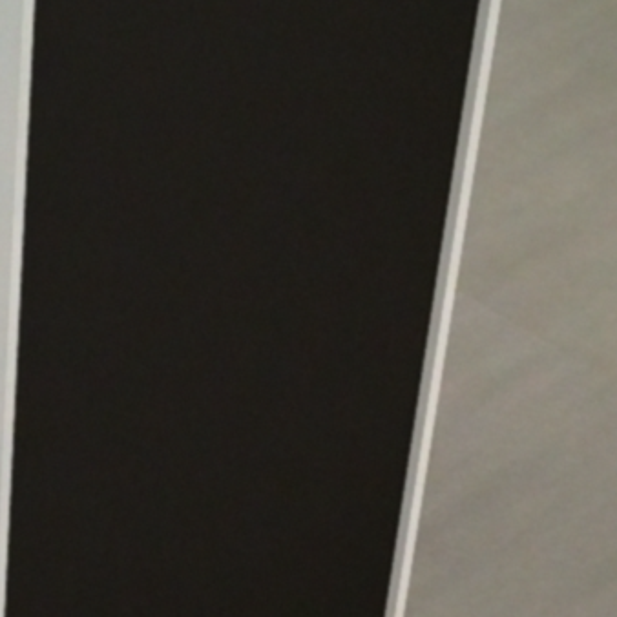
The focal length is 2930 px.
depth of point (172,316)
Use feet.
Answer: 5.5
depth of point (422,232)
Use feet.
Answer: 6.4
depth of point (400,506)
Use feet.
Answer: 7.0
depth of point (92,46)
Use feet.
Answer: 4.8
